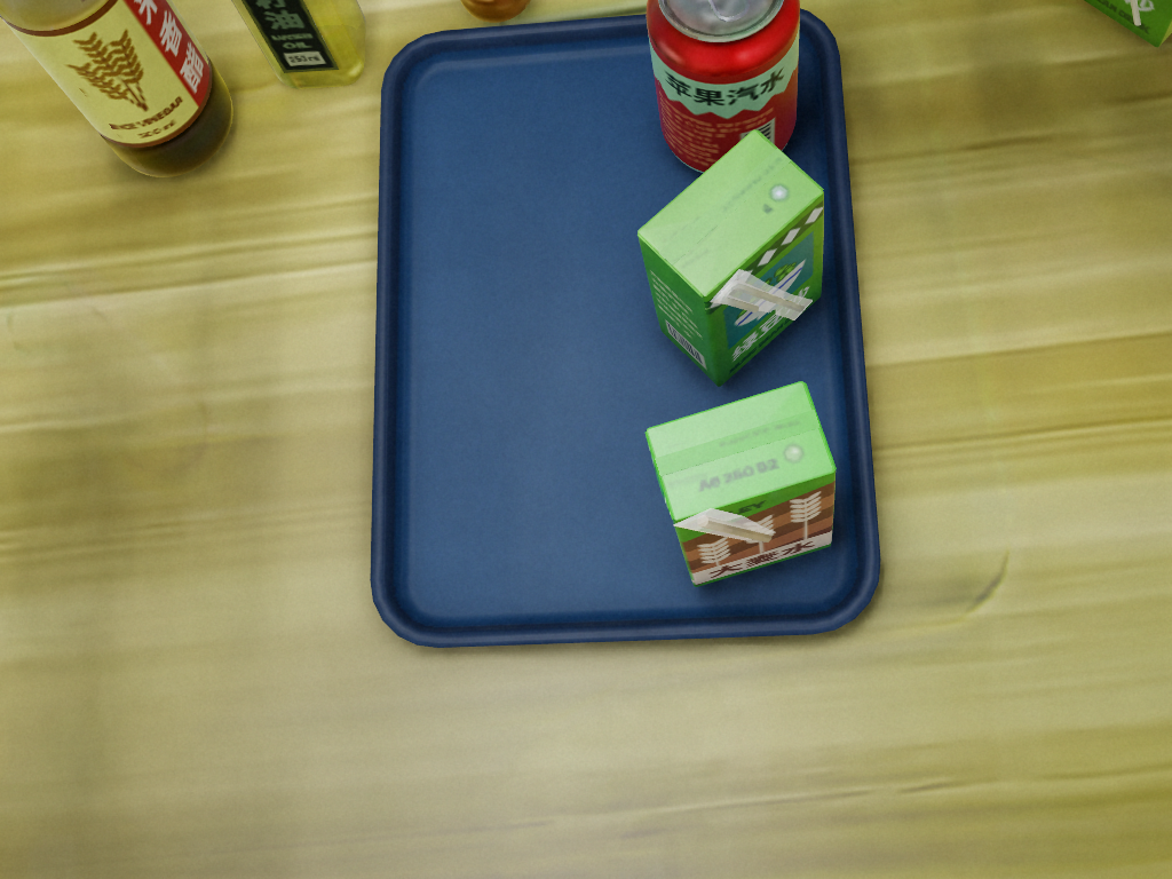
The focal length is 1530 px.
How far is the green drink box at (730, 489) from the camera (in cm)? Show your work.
Real size ~ 6.2 cm
Edge pixels: (668, 509), (833, 458)
Size in the image = sqrt((833 - 668)**2 + (509 - 458)**2) = 173 px
Depth = focal length * real size / size in the image = 1530 * 6.2 / 173 = 54.8 cm
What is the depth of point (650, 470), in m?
0.663
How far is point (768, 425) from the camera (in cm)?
55.4
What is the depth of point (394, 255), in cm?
70.0
